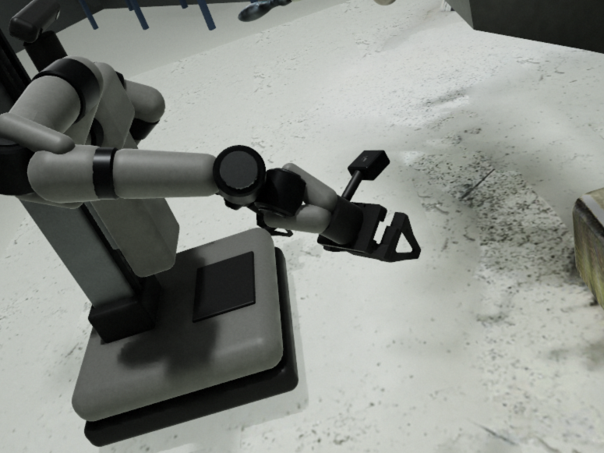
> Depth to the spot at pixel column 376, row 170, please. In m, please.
The camera is 0.82 m from the spot at pixel column 376, row 170.
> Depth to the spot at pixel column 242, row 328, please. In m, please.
The camera is 1.29 m from the spot at pixel column 242, row 328.
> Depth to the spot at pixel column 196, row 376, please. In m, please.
The camera is 1.26 m from the spot at pixel column 196, row 376.
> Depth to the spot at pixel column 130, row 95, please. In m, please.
The camera is 1.32 m from the spot at pixel column 130, row 95.
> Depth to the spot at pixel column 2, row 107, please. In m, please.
The camera is 1.11 m from the spot at pixel column 2, row 107.
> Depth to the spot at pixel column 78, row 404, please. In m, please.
The camera is 1.28 m from the spot at pixel column 78, row 404.
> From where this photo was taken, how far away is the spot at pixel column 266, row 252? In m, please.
That's 1.52 m.
